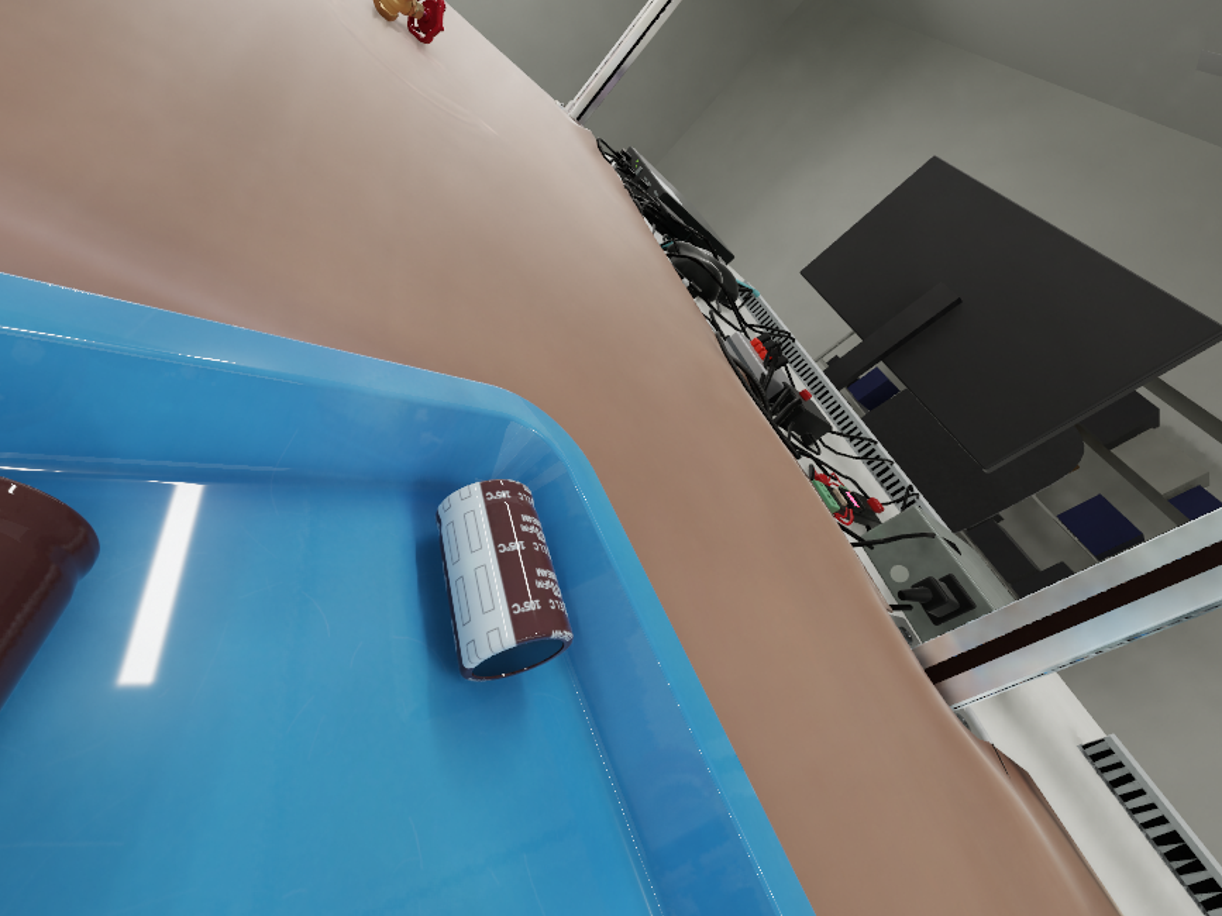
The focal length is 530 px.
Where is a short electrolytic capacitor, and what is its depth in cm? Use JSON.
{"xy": [512, 639], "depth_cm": 12.3}
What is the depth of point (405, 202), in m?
0.31
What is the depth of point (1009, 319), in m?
0.93
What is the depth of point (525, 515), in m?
0.15
